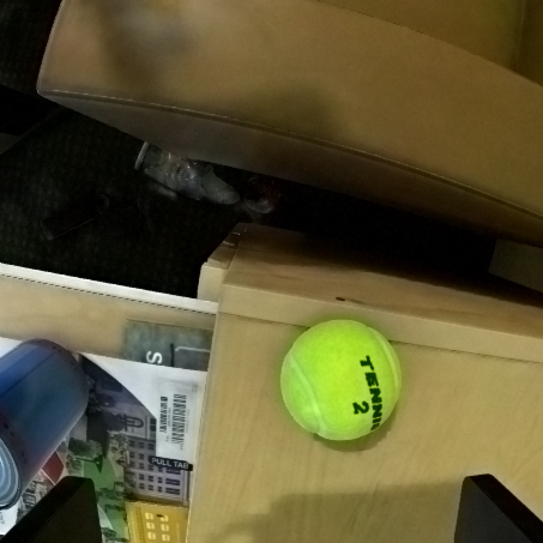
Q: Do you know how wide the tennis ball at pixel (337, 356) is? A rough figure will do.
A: 0.06 m.
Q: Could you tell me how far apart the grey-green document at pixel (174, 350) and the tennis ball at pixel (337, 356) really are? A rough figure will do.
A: 0.13 m.
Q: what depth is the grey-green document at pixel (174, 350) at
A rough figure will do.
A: 0.30 m.
